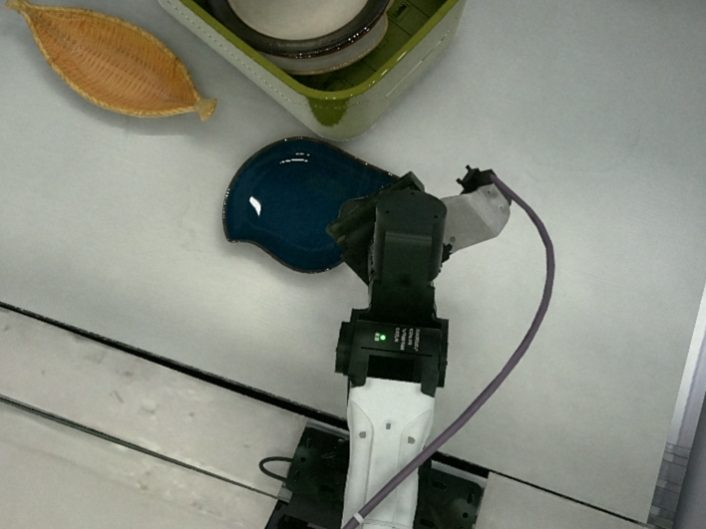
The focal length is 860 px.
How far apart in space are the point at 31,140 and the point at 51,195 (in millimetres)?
77

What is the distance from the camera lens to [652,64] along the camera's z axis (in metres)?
1.039

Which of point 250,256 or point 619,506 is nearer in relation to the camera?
point 619,506

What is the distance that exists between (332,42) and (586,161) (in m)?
0.331

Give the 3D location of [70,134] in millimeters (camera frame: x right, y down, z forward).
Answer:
(-343, -157, 1042)

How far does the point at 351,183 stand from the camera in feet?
3.296

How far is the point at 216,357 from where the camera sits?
38.08 inches

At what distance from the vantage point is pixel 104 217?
1.014 m

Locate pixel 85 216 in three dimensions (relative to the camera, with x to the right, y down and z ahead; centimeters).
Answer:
(-31.7, -5.7, 101.5)

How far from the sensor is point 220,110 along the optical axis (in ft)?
3.422

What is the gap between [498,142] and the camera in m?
1.020

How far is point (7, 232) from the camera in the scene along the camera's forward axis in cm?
101.3

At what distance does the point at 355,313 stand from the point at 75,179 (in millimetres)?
492

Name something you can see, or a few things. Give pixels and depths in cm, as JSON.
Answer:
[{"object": "orange leaf-shaped dish", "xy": [124, 59], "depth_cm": 105.8}]

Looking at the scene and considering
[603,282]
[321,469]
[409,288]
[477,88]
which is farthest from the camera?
[477,88]

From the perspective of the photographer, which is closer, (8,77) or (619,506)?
(619,506)

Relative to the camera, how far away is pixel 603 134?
40.08 inches

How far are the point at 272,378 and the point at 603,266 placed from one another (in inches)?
15.66
